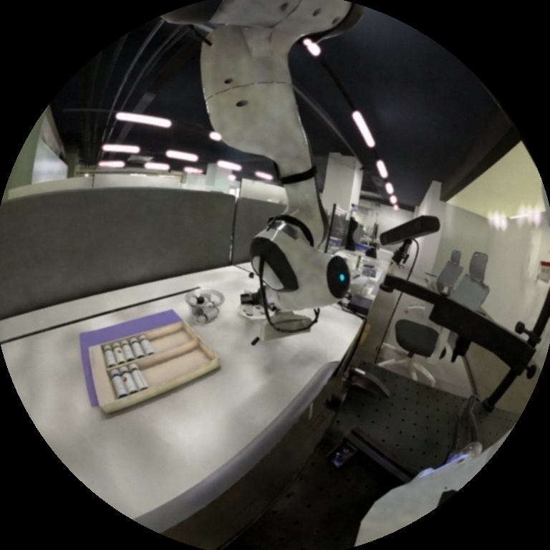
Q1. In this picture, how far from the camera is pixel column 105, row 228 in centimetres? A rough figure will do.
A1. It's roughly 53 centimetres from the lens.

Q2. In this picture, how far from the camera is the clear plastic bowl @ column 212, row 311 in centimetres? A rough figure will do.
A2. It's roughly 54 centimetres from the lens.

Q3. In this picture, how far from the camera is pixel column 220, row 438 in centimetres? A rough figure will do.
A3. It's roughly 24 centimetres from the lens.

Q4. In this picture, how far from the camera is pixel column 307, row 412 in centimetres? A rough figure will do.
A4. It's roughly 91 centimetres from the lens.

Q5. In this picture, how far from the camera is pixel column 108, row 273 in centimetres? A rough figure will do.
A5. It's roughly 58 centimetres from the lens.

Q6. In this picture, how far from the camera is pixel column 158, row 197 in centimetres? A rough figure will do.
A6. It's roughly 67 centimetres from the lens.

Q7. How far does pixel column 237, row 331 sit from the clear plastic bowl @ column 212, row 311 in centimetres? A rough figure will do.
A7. About 9 centimetres apart.

